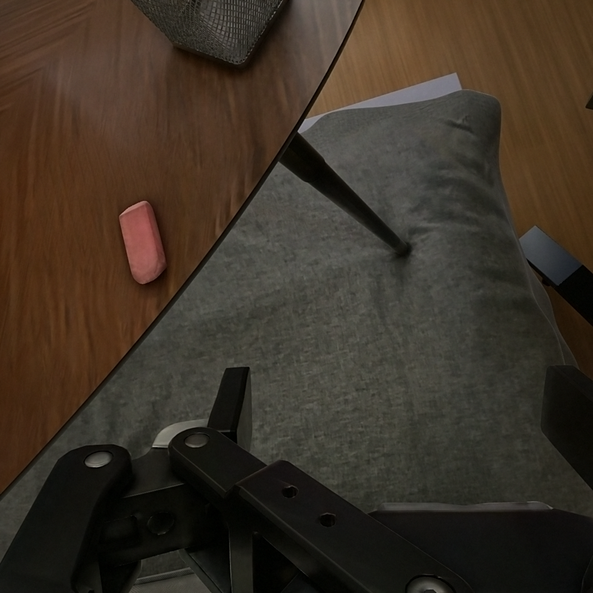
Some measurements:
Question: Depth check: which is nearer the camera, pixel (551,498) or the pink eraser at (135,236)?
Answer: The pink eraser at (135,236)

Question: Depth check: which is nearer the camera, pixel (87,73) or pixel (378,192)?
Answer: Pixel (87,73)

Question: Depth check: which is nearer the camera, pixel (402,195) or pixel (1,291)?
Answer: Pixel (1,291)

Question: Depth check: which is nearer the camera, pixel (59,365) or pixel (360,454)?
Answer: Pixel (59,365)

Question: The pink eraser at (135,236) is how far from pixel (87,73)?
Answer: 152 mm

